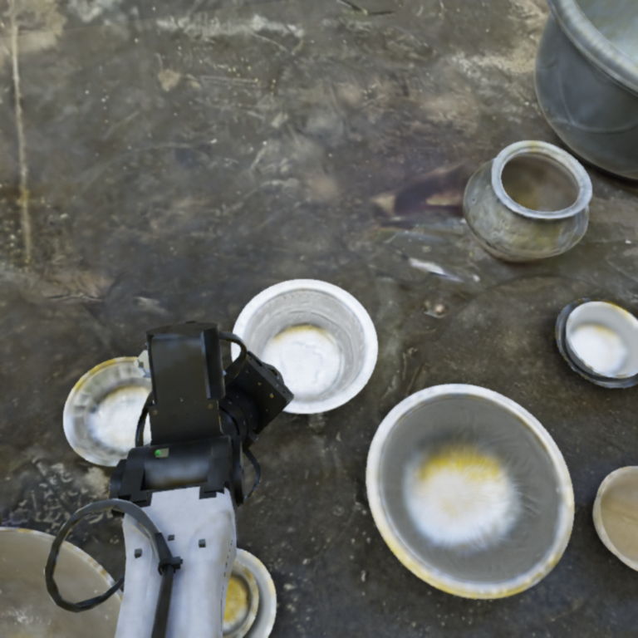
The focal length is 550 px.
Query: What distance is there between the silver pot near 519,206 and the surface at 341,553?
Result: About 47.9 cm apart.
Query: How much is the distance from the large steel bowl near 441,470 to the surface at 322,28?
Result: roughly 81.4 cm
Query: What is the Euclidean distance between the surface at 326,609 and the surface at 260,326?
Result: I'd say 33.1 cm.
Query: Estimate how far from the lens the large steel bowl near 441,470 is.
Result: Approximately 66.0 cm.
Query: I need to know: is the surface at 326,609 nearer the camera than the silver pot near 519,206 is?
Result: Yes.
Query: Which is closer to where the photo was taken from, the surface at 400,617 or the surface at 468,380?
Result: That's the surface at 400,617.
